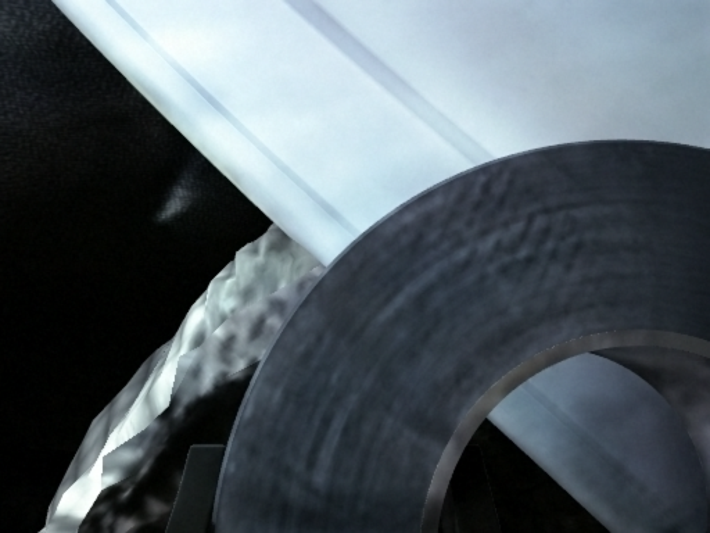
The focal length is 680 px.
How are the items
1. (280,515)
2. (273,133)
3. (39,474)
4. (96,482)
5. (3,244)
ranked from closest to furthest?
(280,515) < (96,482) < (273,133) < (3,244) < (39,474)

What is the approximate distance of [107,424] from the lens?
245mm

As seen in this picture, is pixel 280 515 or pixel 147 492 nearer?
pixel 280 515

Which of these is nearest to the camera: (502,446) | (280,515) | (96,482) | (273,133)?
(280,515)

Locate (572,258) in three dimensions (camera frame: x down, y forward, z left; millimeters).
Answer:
(-1, 127, -41)

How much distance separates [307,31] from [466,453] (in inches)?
6.23

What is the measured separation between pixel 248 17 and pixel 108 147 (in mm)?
121

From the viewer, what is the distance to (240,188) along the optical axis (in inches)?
9.35

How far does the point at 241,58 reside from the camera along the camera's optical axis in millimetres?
231

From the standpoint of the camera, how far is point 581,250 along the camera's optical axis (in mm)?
127

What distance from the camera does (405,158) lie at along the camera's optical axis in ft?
0.725

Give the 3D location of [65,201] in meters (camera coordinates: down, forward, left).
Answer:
(-0.030, 0.319, 0.136)

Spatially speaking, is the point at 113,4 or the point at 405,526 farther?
the point at 113,4

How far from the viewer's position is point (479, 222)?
0.417 feet

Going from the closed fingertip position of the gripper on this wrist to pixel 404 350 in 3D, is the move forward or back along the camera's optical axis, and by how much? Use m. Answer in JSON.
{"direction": "back", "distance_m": 0.019}

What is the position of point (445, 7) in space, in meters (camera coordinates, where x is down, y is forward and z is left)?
(-0.091, 0.238, -0.032)

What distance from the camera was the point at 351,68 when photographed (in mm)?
229

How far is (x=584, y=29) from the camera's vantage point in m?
0.234

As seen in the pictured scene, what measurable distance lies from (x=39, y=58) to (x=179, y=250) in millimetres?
118

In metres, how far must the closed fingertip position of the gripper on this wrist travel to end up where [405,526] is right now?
0.026

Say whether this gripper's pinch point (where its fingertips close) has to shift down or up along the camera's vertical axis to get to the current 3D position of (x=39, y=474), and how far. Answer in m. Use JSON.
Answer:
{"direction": "down", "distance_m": 0.113}

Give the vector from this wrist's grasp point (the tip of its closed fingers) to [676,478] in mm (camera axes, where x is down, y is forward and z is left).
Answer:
(18, 53, -96)

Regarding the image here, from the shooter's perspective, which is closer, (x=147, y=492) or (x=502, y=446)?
(x=147, y=492)

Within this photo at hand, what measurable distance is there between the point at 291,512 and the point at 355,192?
12.2 cm

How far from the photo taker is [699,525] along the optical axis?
0.192 meters

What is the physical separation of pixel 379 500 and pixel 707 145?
0.567ft

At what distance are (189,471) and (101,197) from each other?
23.2 centimetres
